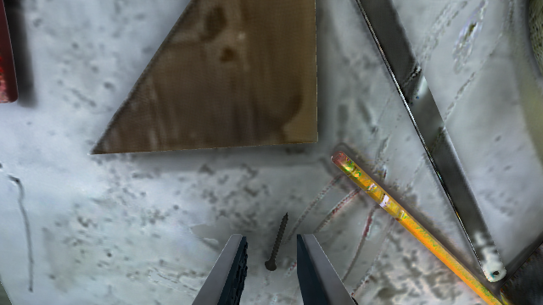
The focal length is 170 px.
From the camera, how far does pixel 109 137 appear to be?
0.074 m

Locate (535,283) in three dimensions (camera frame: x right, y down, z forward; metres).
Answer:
(0.161, 0.080, 0.106)

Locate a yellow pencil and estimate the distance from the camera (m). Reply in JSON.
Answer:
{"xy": [392, 204], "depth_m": 0.096}

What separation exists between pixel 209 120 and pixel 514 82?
15.1 cm

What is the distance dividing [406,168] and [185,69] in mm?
121

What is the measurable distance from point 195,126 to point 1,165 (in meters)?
0.119

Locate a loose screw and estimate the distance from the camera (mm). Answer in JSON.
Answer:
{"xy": [271, 266], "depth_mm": 106}

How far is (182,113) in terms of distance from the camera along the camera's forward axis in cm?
7.2

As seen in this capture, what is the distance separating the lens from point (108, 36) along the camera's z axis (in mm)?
81

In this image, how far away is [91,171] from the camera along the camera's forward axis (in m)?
0.097

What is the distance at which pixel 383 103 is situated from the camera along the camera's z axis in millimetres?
90

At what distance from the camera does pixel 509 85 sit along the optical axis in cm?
8.8

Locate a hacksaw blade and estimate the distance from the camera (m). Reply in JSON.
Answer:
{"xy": [443, 152], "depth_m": 0.094}

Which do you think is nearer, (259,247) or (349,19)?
(349,19)

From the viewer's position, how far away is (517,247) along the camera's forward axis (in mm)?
114

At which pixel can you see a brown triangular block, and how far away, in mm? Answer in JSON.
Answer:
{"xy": [198, 102], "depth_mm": 71}

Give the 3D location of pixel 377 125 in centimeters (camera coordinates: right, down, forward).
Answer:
(5.6, -1.4, 9.3)

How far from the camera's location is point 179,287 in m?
0.118

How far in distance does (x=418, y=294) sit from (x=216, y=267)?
0.148m

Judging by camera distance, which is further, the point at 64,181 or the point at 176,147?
the point at 64,181
